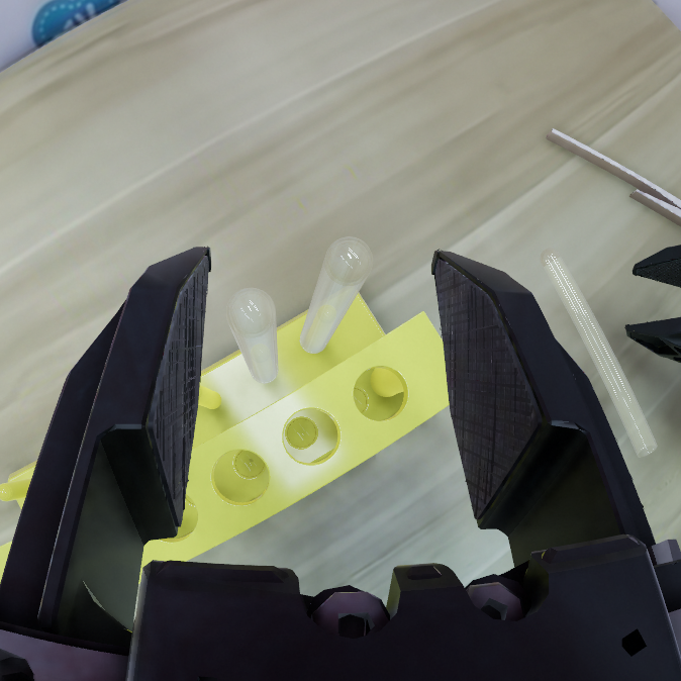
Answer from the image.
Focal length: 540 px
What distance separates the surface at <84, 343> from the camera in meters? Digits only. -> 0.29
Can you estimate how far the clear test tube at <555, 262> is from the surface at <84, 343> in meters? Digits only. -> 0.29
What's the distance from my viewpoint to the clear test tube at <555, 262> in meters? Digits only. -> 0.32
So how far is the surface at <128, 174> from the surface at <184, 353> in meters? Digits only. -> 0.28
Please tell me the depth of the surface at <387, 469> as seen from the camera. Report lengths in meters. Digits only. -> 0.30
Along the viewing direction, how far away is the surface at <326, 595> in meters? Digits only. -> 0.03
